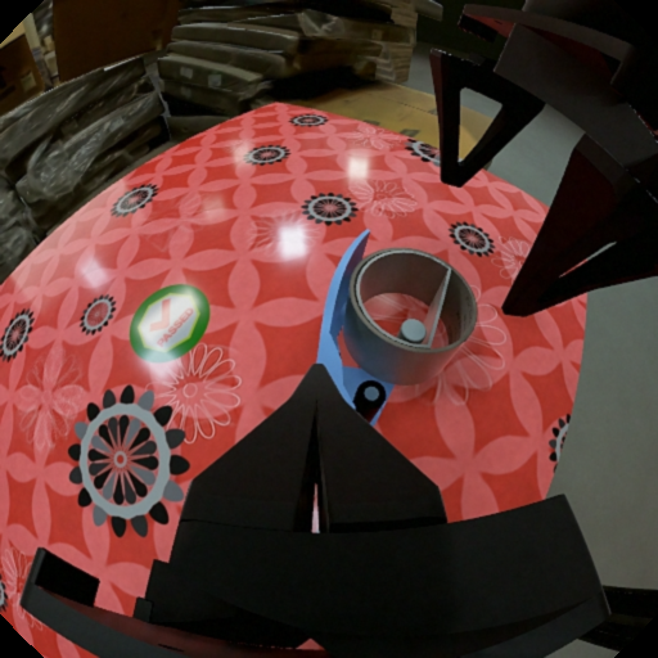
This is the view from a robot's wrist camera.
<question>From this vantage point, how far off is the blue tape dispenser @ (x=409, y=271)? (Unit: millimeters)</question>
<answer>208mm</answer>
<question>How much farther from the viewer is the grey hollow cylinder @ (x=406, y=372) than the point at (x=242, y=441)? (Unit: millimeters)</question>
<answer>118mm</answer>
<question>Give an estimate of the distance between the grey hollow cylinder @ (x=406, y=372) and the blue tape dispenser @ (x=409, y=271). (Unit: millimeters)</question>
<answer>76mm</answer>
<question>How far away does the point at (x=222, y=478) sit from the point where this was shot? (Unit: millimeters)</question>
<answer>44mm</answer>
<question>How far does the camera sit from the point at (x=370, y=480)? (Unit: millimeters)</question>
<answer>46mm</answer>
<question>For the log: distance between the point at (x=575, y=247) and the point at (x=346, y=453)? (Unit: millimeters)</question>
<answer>73mm</answer>
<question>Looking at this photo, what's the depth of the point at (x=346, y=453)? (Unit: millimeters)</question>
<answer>54mm</answer>
